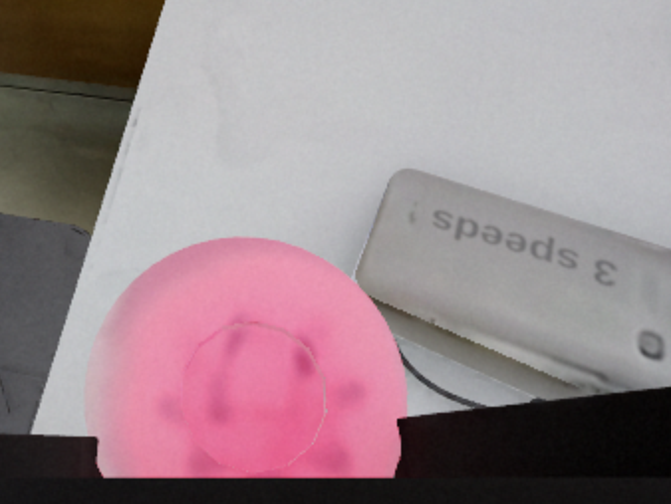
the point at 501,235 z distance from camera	0.20 m.
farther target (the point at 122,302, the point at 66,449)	The point at 122,302.
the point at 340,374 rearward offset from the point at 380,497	0.08 m.
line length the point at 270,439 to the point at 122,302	0.03 m.
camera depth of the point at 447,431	0.08 m.
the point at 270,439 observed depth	0.10 m.
